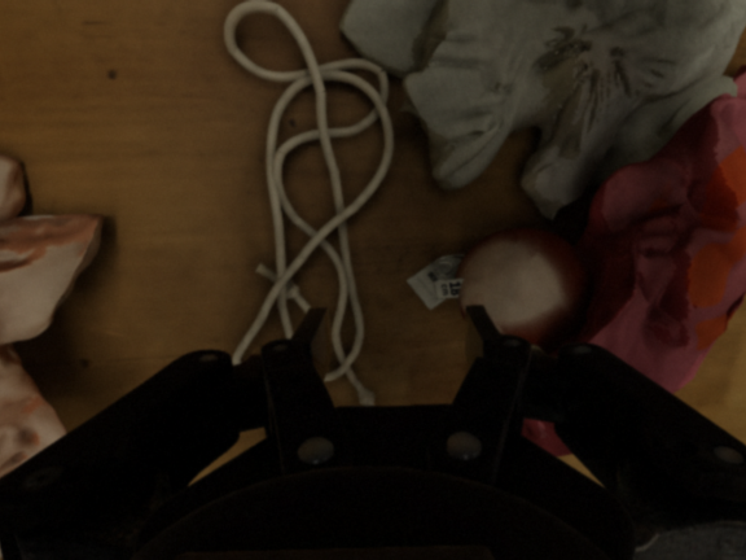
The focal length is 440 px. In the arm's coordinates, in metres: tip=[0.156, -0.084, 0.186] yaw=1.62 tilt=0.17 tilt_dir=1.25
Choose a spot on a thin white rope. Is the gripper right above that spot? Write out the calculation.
Thin white rope: at (305, 77)
Spot straight below the gripper: (378, 260)
Gap right in the image ~ -0.037 m
Gap up in the image ~ 0.107 m
Image right, in the arm's axes = (cos(yaw), sin(yaw)) = (cos(1.62), sin(1.62)) = (-0.049, 0.999)
Image up, in the arm's axes = (-sin(yaw), cos(yaw)) = (-0.999, -0.049)
Move = gap right * image right + gap up * image up = -0.037 * (-0.049, 0.999) + 0.107 * (-0.999, -0.049) = (-0.105, -0.042) m
Target = tip + move = (0.156, -0.084) + (-0.105, -0.042) = (0.051, -0.126) m
Distance to move = sqrt((-0.105)**2 + (-0.042)**2) = 0.113 m
Lined up (within 0.02 m)? 0.113 >= 0.02, so no
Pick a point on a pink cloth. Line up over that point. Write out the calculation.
Pink cloth: at (637, 248)
Spot straight below the gripper: (378, 260)
Gap right in the image ~ 0.111 m
Gap up in the image ~ 0.027 m
Image right, in the arm's axes = (cos(yaw), sin(yaw)) = (cos(1.62), sin(1.62)) = (-0.049, 0.999)
Image up, in the arm's axes = (-sin(yaw), cos(yaw)) = (-0.999, -0.049)
Move = gap right * image right + gap up * image up = 0.111 * (-0.049, 0.999) + 0.027 * (-0.999, -0.049) = (-0.032, 0.110) m
Target = tip + move = (0.156, -0.084) + (-0.032, 0.110) = (0.124, 0.026) m
Distance to move = sqrt((-0.032)**2 + 0.110**2) = 0.115 m
Lined up before the move (within 0.02 m)? 0.115 >= 0.02, so no
